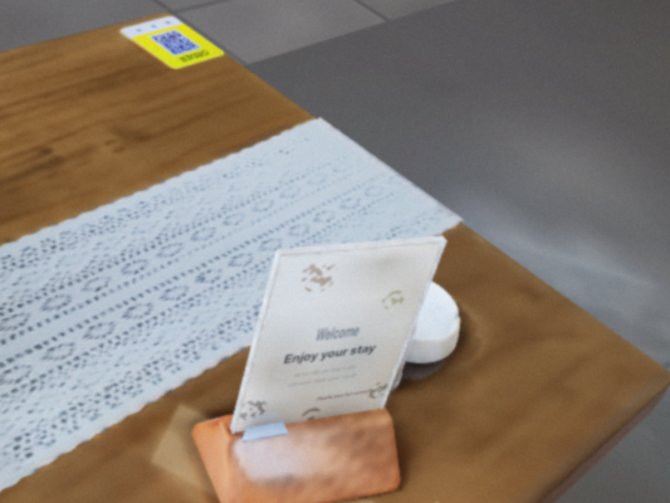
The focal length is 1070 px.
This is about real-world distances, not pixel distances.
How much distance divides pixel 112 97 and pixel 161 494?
49.1 cm

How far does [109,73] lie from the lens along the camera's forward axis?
1.112m

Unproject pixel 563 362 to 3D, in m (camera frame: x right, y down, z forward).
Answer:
(0.199, 0.097, 0.936)

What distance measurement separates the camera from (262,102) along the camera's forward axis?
1.143 m

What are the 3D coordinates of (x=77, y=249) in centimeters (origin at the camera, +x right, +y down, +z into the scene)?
(-21.4, -0.2, 89.0)

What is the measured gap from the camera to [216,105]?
3.664 feet

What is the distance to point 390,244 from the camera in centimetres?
66.3

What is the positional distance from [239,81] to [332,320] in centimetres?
53.9

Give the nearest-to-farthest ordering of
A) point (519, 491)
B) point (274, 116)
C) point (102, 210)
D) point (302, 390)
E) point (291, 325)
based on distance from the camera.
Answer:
point (291, 325) < point (302, 390) < point (519, 491) < point (102, 210) < point (274, 116)

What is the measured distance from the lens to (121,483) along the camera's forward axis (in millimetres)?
719

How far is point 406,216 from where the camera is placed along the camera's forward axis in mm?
1047

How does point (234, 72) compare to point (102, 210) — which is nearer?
point (102, 210)

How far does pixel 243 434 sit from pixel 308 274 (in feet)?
0.450

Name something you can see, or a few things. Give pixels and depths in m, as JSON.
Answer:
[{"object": "menu card", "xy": [304, 424], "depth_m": 0.741}]

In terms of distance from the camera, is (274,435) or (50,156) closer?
(274,435)

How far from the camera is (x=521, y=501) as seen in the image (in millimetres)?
799

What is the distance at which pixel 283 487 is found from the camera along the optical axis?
728 millimetres

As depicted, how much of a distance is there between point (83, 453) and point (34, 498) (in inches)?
1.97
